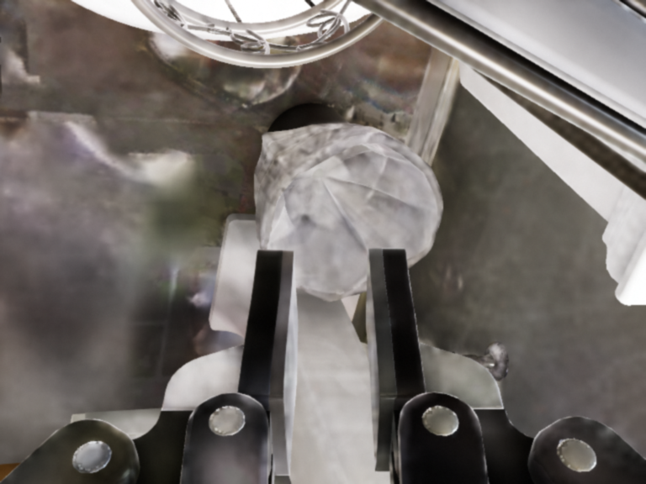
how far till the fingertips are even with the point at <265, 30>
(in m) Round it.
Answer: 0.26 m.
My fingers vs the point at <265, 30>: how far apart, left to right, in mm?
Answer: Left: 33 mm.
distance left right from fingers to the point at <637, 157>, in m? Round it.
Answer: Right: 0.06 m.
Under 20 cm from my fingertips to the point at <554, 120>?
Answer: Yes.
